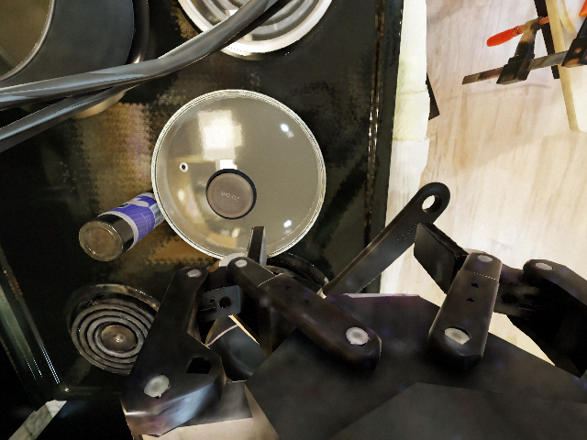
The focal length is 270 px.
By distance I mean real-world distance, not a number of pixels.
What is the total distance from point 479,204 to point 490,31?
2.337 feet

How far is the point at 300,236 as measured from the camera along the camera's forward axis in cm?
34.2

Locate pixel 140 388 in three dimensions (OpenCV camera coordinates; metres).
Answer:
(-0.036, 0.039, 0.062)

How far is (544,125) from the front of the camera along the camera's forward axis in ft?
4.02

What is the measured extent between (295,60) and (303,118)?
2.46 inches

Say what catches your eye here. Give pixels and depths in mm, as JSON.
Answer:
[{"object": "stove burner coil", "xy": [127, 329], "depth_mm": 411}, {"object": "glass lid", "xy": [261, 181], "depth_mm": 300}, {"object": "spice jar", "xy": [147, 213], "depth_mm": 309}]

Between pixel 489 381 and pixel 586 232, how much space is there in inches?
75.65

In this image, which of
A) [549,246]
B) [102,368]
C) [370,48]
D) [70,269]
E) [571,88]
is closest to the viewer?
[370,48]

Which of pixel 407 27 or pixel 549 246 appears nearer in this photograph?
pixel 407 27

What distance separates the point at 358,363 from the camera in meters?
0.07

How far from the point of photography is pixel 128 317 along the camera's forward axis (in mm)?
403

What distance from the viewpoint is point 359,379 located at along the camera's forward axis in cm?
6.7

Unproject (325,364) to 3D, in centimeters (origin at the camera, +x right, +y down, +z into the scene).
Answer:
(0.8, 3.8, 7.1)

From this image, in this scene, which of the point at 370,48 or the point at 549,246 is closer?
the point at 370,48

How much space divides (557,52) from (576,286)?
570mm

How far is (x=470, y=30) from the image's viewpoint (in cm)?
109.2

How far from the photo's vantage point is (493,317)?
1.57m

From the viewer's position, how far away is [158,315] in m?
0.08
